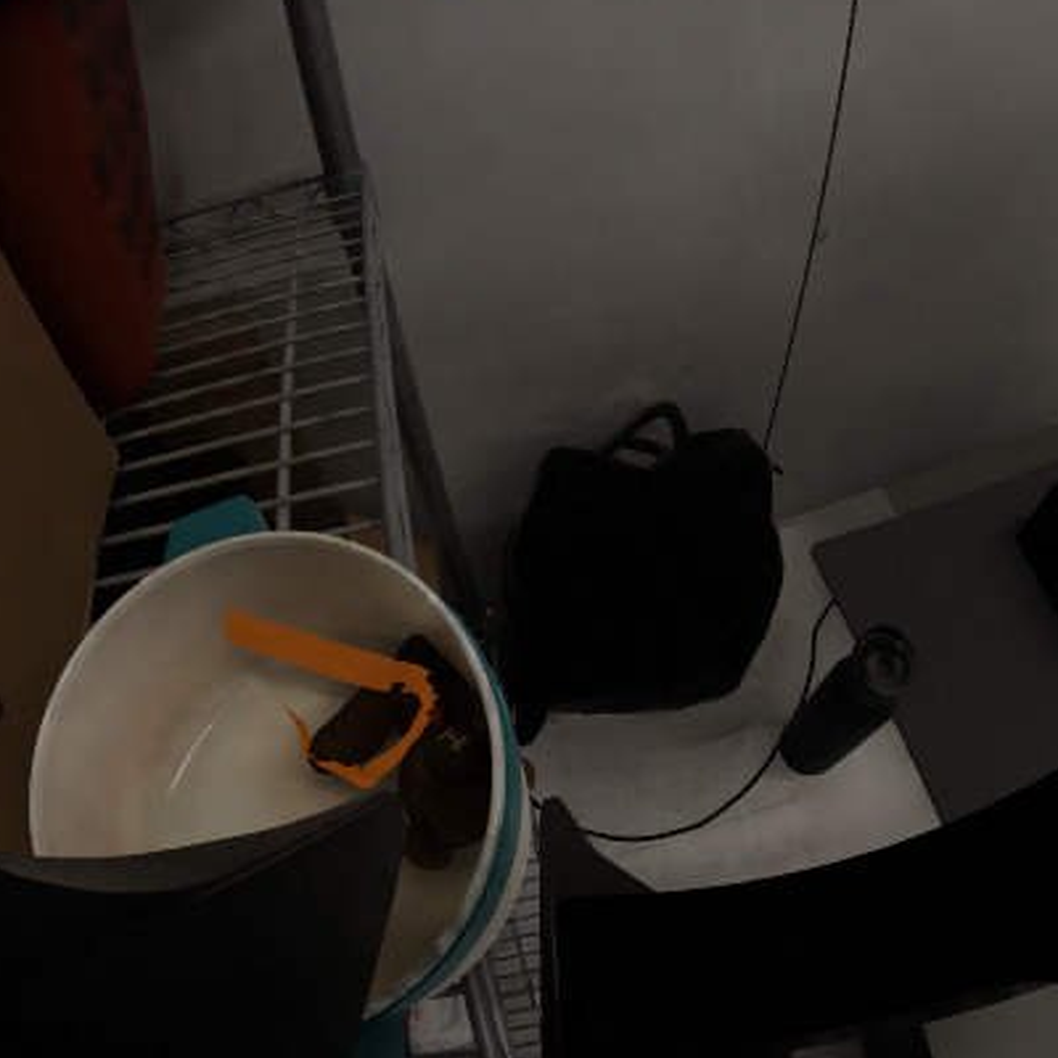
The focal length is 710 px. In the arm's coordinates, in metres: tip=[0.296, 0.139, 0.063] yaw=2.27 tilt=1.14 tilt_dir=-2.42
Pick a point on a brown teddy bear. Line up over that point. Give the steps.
Brown teddy bear: at (416, 707)
Where the gripper would land: (513, 861)
Error right in the image: about -0.026 m
Error up in the image: about 0.039 m
Image right, in the arm's axes = (cos(yaw), sin(yaw)) = (cos(2.27), sin(2.27)) = (-0.644, 0.765)
Image up, in the arm's axes = (-sin(yaw), cos(yaw)) = (-0.765, -0.644)
Move = error right * image right + error up * image up = -0.026 * (-0.644, 0.765) + 0.039 * (-0.765, -0.644) = (-0.013, -0.045) m
Target = tip + move = (0.296, 0.139) + (-0.013, -0.045) = (0.283, 0.094) m
Distance to move = sqrt((-0.013)^2 + (-0.045)^2) = 0.047 m
Lined up to begin with (within 0.02 m)? 0.047 >= 0.02, so no
